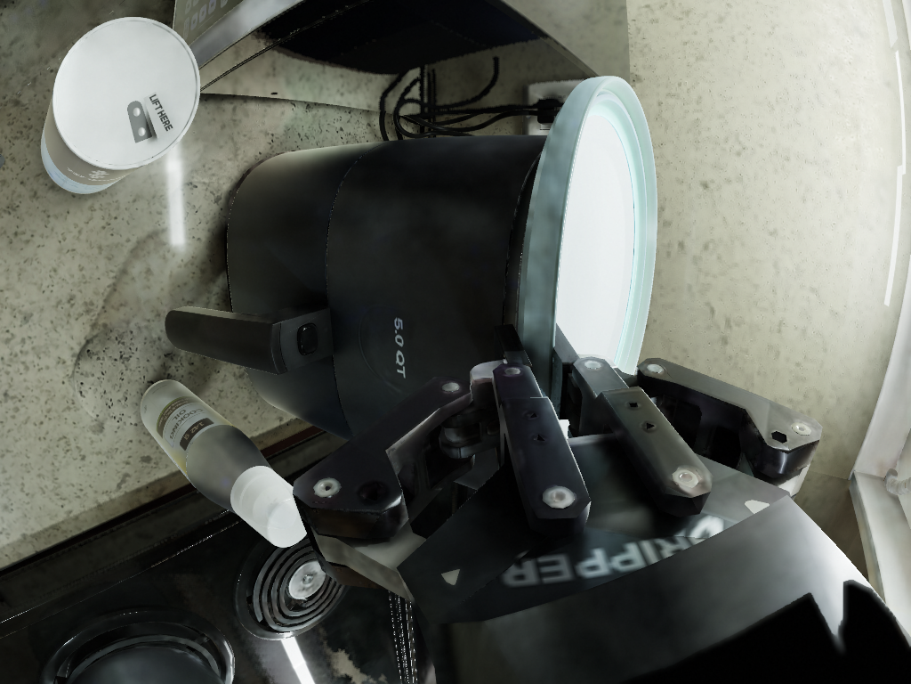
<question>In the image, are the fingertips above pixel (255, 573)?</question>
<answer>Yes</answer>
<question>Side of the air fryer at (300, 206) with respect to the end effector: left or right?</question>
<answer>Left</answer>
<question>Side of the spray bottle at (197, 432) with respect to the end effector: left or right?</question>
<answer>Left</answer>
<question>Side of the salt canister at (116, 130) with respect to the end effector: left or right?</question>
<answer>Left</answer>
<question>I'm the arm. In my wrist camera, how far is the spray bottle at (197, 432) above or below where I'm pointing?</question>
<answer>Down by 86 mm</answer>
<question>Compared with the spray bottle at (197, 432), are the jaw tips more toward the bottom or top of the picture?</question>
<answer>Top</answer>
